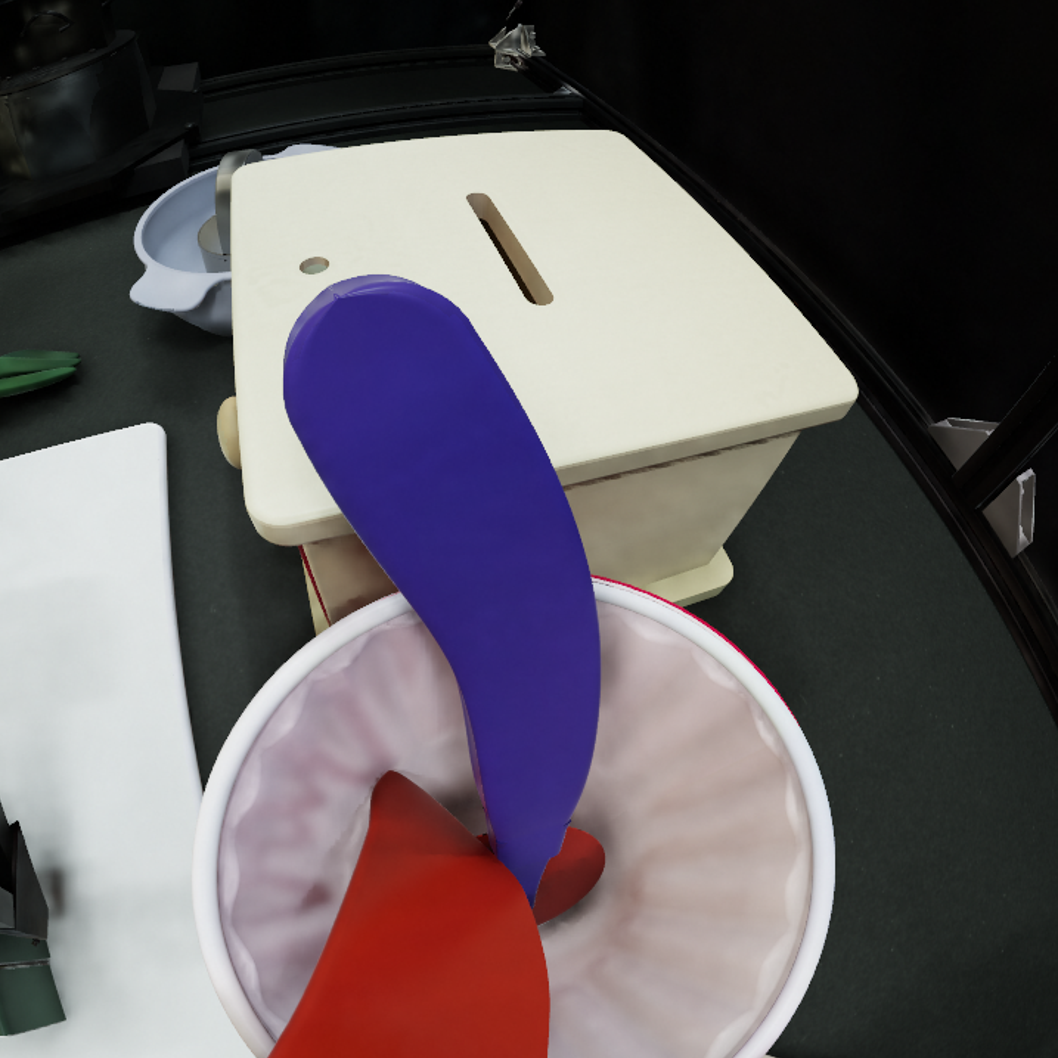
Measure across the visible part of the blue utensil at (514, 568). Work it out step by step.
Physical size ≈ 2.6 cm
Edge pixels: (416, 613), (581, 538)
Size in pixels = √((581 − 416)² + (613 − 538)²) = 181 px
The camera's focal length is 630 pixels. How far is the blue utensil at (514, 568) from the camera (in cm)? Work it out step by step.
Depth = focal length × physical size / size in pixels = 630 × 2.6 / 181 = 9.0 cm
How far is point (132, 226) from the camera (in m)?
0.36
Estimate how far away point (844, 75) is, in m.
0.24
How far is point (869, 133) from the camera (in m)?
0.24
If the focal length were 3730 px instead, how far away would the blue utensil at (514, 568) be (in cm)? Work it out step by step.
Depth = focal length × physical size / size in pixels = 3730 × 2.6 / 181 = 53.6 cm
